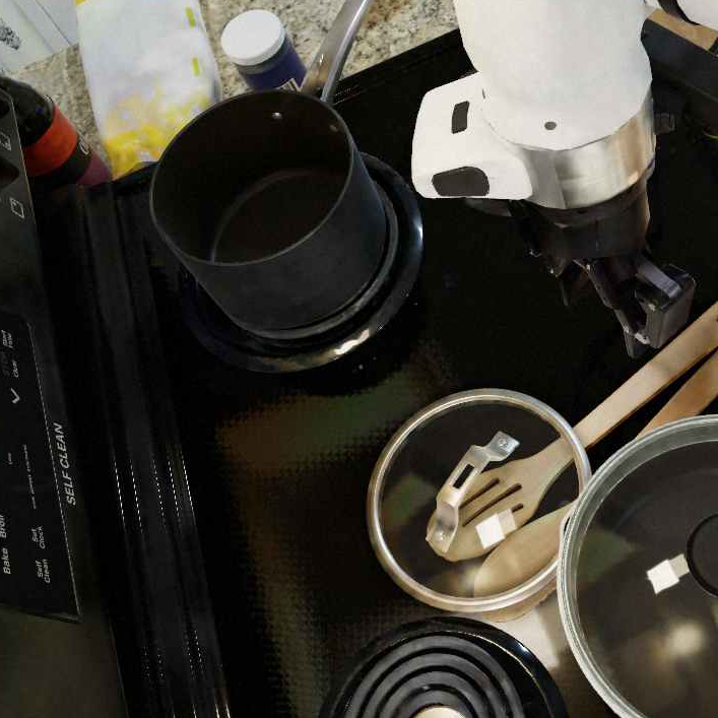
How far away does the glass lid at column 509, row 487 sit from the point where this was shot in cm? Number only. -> 81.7
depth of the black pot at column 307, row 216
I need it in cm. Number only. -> 99.5
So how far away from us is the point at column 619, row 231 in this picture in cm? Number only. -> 59.2
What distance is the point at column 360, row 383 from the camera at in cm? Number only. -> 92.1
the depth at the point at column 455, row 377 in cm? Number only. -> 89.8
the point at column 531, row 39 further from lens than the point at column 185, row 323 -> No.
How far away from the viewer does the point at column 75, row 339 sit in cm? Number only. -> 98.9
